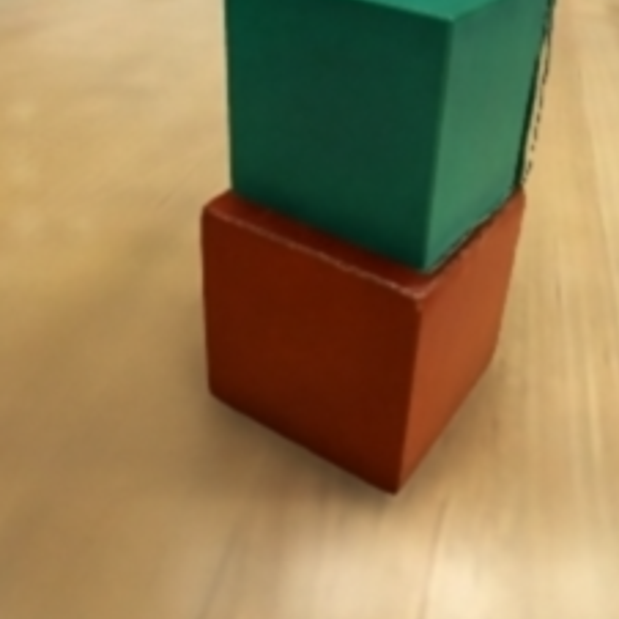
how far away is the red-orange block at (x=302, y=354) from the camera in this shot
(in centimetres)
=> 14.6
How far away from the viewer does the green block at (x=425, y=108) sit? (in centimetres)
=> 10.8
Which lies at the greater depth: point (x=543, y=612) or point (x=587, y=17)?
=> point (x=587, y=17)
